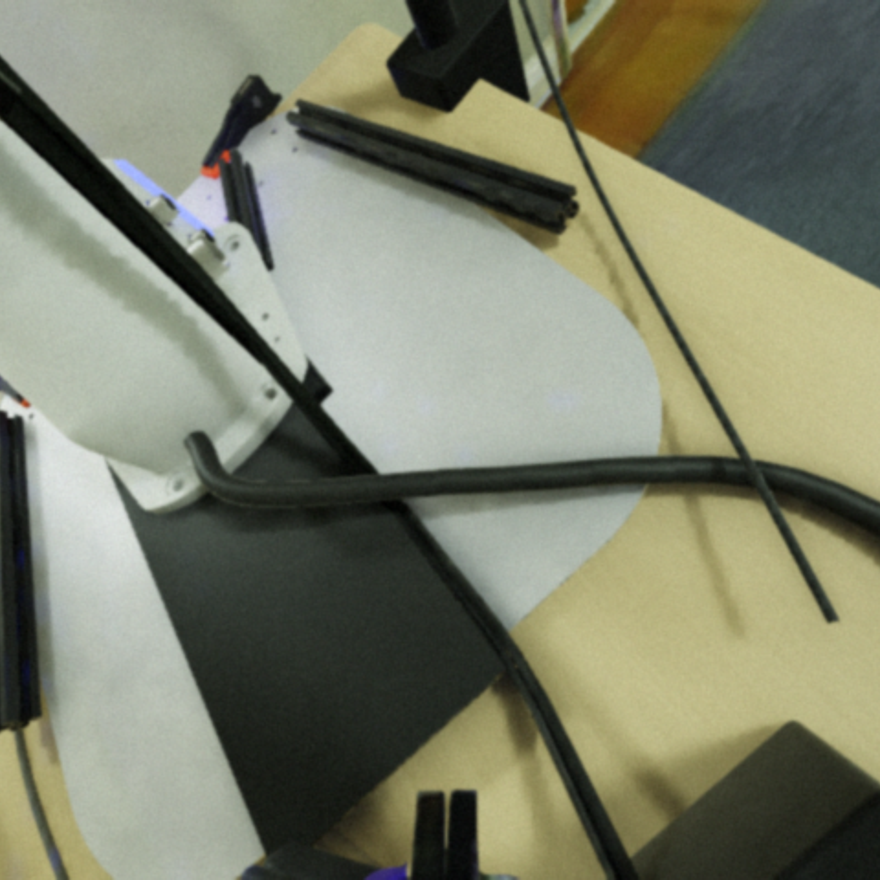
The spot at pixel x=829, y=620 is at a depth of 169 millimetres.
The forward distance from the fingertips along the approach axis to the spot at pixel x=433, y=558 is 98 millimetres.
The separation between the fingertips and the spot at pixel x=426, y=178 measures 347 millimetres.
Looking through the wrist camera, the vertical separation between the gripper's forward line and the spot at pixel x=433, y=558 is 64 millimetres up.
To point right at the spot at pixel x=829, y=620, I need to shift 131 millimetres right and 51 millimetres up.
